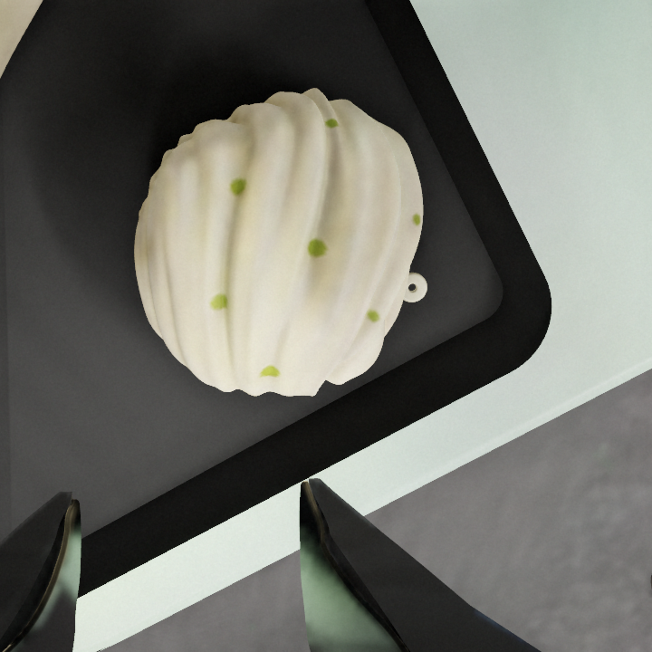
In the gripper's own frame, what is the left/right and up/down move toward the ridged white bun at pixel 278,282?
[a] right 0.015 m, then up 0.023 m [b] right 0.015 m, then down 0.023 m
[a] right 0.015 m, then up 0.023 m

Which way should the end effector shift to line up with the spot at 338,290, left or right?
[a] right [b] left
[a] right

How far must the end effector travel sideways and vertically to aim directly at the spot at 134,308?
Left 0.012 m, then up 0.004 m

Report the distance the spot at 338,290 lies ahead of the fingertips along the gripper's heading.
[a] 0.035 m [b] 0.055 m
[a] 0.035 m

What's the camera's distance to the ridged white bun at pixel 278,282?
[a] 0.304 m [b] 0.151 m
[b] 0.151 m

